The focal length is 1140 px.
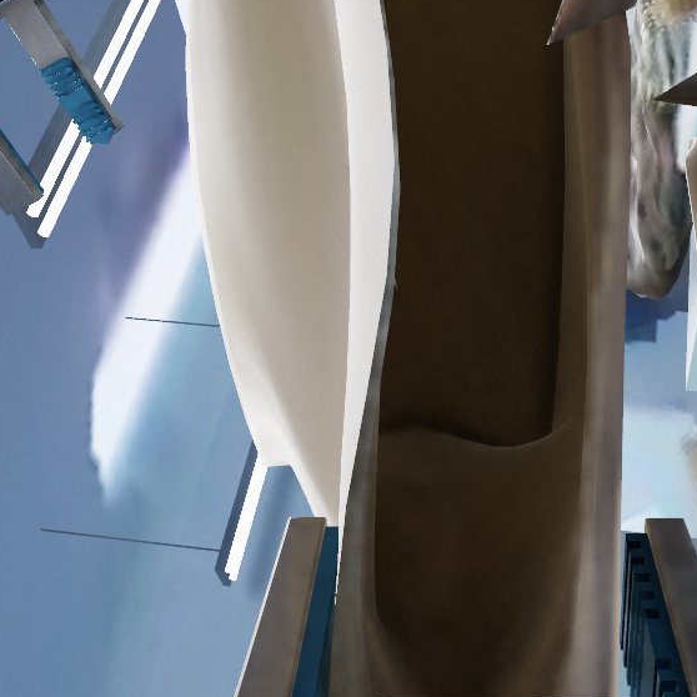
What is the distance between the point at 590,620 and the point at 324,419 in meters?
0.140

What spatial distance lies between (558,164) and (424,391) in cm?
8.7

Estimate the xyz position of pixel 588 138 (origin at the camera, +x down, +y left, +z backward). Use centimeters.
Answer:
(-3.3, -3.8, -17.6)

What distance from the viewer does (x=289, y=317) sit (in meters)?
0.295

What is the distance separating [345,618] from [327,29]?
15.5 centimetres

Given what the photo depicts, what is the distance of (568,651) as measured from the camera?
0.539ft

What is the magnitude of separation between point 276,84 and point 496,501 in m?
0.122

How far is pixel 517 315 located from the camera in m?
0.368

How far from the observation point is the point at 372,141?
0.482 feet

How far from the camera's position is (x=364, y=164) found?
157 mm

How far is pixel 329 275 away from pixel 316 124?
0.036 meters

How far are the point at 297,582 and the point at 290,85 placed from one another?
15.3cm

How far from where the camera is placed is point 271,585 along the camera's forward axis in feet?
0.529

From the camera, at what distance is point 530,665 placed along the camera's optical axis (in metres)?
0.202

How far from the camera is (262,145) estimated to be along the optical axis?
0.297 metres

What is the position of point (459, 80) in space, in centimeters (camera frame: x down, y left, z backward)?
(-8.8, -3.6, -36.7)

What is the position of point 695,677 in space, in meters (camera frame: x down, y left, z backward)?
(0.040, -0.043, -0.139)

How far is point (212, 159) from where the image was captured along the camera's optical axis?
0.334 metres
